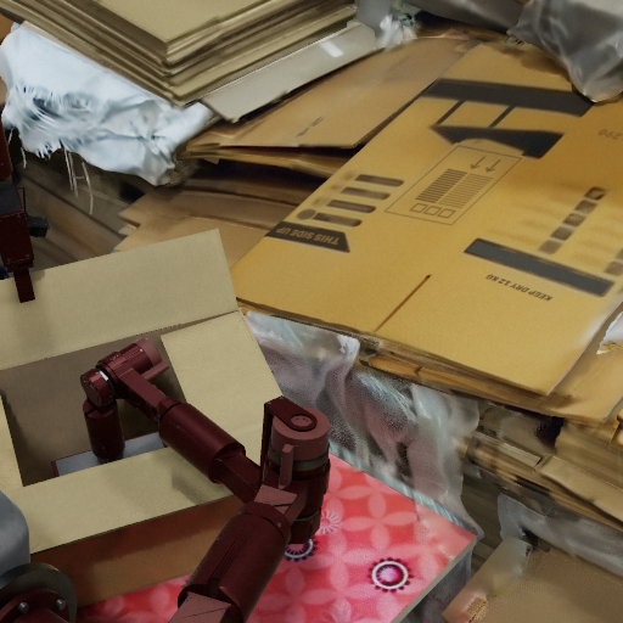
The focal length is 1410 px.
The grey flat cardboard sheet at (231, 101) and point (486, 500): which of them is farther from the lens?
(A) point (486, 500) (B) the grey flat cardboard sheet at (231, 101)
(B) the grey flat cardboard sheet at (231, 101)
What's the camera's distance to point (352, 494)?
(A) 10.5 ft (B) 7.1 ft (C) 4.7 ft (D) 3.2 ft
(B) 7.1 ft
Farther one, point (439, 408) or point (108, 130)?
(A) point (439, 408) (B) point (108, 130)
(B) point (108, 130)
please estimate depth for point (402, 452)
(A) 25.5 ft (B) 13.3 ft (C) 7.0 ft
(C) 7.0 ft
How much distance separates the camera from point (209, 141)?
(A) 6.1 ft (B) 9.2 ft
(B) 9.2 ft
